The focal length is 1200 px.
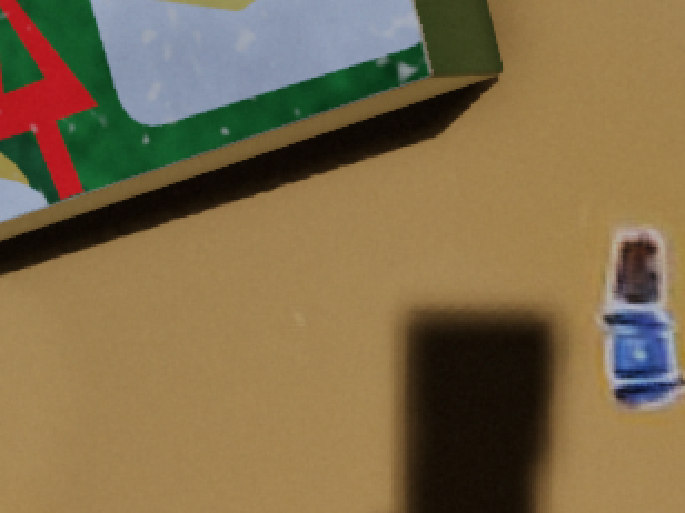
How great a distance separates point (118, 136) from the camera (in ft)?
0.637

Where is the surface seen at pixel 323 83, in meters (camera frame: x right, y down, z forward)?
(-0.003, -0.025, 0.180)

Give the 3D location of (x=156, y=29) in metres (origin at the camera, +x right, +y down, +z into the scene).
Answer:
(-0.028, -0.034, 0.189)

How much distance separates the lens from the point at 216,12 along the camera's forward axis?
18.5 cm

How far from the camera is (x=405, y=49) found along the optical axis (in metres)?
0.175

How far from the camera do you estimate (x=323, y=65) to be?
0.589 ft

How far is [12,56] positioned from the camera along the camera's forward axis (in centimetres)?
19.9

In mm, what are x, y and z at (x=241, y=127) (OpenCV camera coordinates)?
(-15, -19, 186)

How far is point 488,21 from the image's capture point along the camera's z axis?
20.9cm

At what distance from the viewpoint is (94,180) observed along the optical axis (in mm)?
197

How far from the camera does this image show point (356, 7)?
0.176 metres

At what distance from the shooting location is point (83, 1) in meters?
0.193
